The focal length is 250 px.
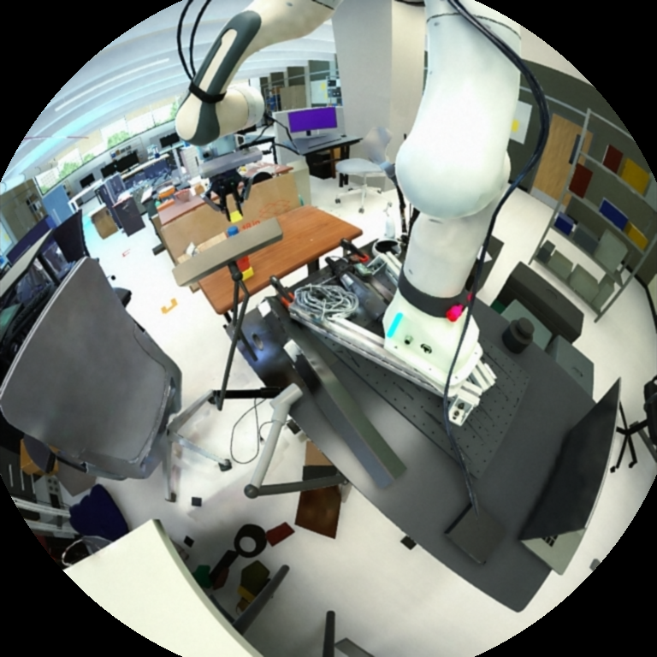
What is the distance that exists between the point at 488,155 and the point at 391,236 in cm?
57.3

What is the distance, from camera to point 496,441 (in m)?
0.389

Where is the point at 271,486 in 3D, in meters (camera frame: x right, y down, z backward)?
(-0.085, 0.235, -0.310)

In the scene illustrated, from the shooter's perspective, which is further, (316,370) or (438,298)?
(316,370)

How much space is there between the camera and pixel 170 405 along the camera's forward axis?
781 mm

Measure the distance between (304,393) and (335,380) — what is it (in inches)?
2.70

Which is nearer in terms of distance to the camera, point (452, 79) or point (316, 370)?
point (452, 79)

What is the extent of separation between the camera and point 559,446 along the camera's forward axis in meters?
0.357

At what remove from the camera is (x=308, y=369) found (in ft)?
1.641

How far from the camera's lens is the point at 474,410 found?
1.423 feet

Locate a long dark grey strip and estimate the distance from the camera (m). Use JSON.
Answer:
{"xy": [358, 428], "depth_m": 0.421}

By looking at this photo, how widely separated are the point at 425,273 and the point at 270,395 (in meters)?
0.333

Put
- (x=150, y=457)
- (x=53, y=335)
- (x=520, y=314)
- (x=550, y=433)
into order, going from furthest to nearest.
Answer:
(x=520, y=314) → (x=150, y=457) → (x=550, y=433) → (x=53, y=335)

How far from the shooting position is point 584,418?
1.042 feet

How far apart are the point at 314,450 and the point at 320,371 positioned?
2.471 ft

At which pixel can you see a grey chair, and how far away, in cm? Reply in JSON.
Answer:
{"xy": [103, 377], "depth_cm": 44.0}

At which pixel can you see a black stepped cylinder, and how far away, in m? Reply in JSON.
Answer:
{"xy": [516, 330], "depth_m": 0.504}

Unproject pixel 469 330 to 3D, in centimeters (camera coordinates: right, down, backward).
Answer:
(25.0, 0.4, -39.2)

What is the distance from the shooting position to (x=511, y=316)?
49.97 inches

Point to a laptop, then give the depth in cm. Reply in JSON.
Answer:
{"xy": [587, 435], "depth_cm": 26.7}

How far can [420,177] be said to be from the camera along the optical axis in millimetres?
185
